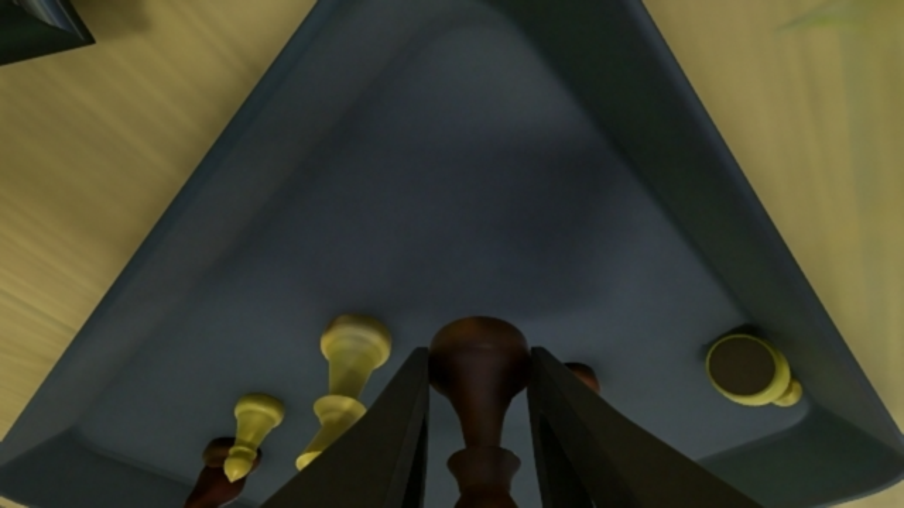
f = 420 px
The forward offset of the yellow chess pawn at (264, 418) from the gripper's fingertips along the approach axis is 54 mm.
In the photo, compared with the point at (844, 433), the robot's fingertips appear higher.
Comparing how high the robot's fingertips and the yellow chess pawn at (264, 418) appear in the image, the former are higher.
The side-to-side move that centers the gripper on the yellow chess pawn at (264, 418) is 90 mm to the left.
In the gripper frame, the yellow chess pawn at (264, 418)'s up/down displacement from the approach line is 80 mm down.
